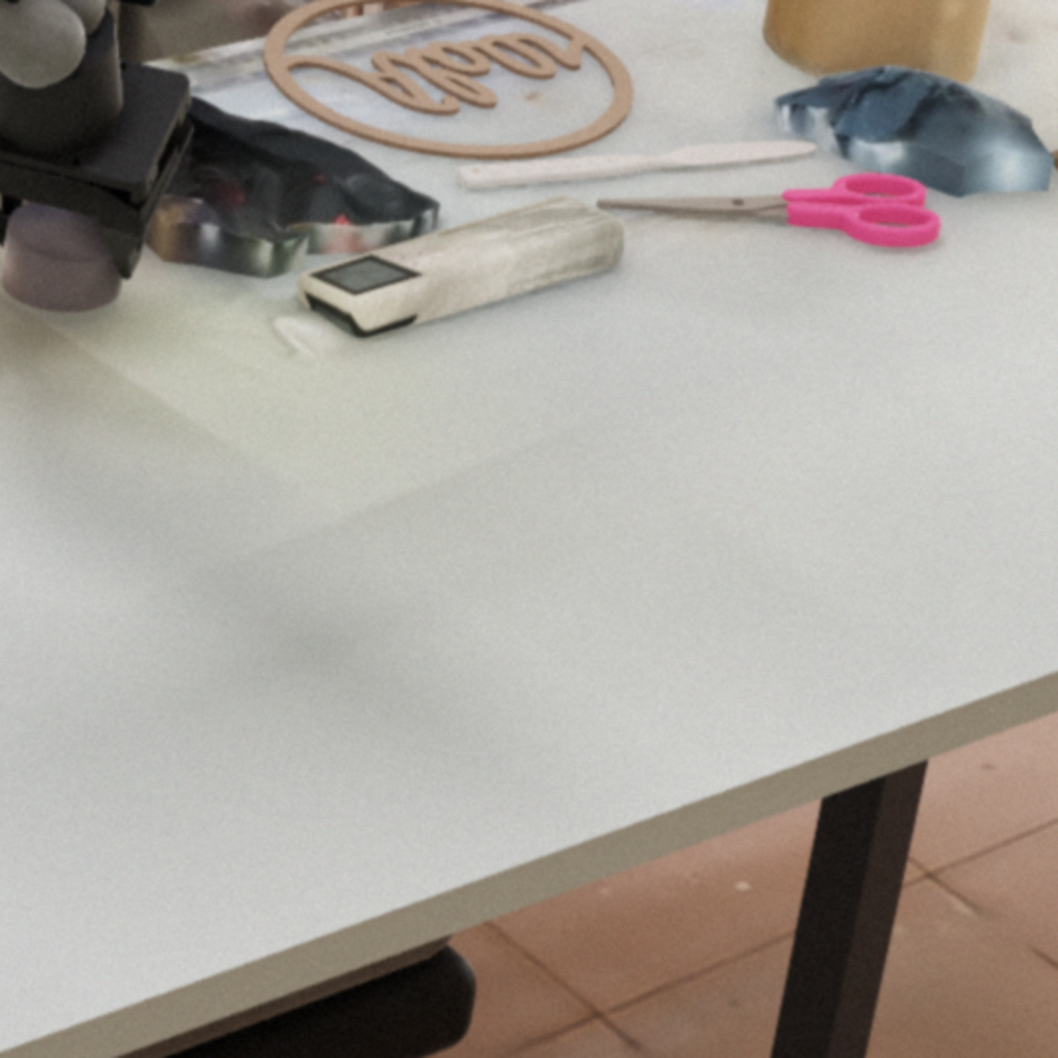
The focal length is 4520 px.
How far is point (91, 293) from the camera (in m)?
1.994
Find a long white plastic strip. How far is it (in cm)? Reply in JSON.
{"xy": [640, 162], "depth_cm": 217.9}
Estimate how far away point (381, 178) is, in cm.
210.0
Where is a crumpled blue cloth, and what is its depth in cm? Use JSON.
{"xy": [958, 121], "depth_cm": 219.8}
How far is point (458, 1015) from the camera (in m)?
2.814
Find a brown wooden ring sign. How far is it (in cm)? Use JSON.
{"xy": [470, 91], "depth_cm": 223.5}
